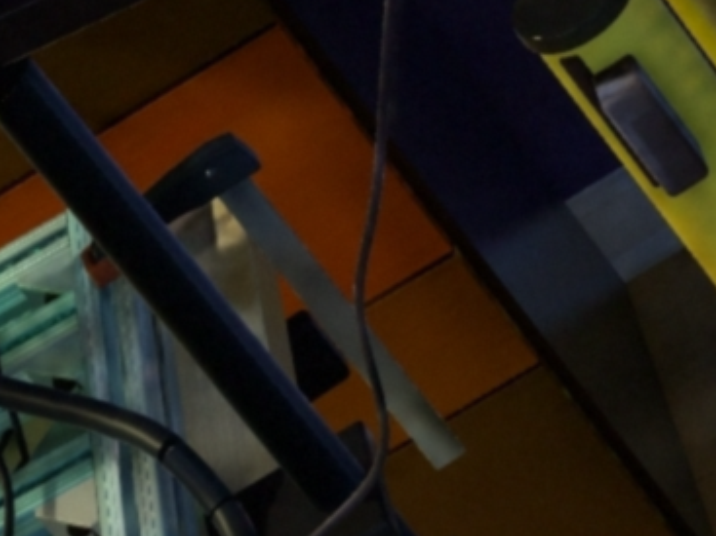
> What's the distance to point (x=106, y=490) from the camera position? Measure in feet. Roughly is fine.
Somewhere near 9 ft.
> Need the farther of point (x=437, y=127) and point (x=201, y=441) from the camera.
Point (x=437, y=127) is further away.
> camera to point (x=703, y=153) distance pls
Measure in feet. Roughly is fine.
I'd say 9 ft.
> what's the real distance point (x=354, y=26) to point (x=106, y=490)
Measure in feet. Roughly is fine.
My estimate is 3 ft.
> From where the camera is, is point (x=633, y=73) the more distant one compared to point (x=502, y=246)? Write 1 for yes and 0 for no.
0
